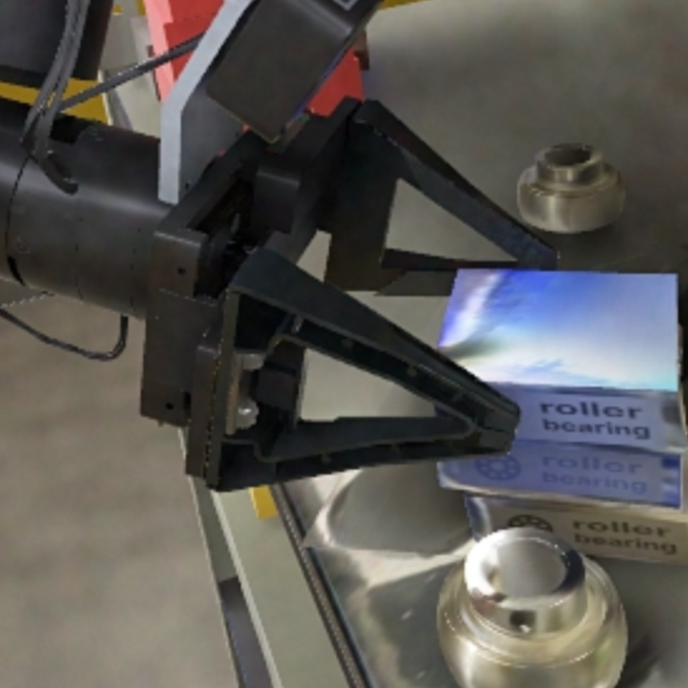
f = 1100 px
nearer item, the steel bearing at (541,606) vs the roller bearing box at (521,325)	the steel bearing
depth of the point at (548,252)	356 mm
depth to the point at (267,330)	282 mm
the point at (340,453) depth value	305 mm
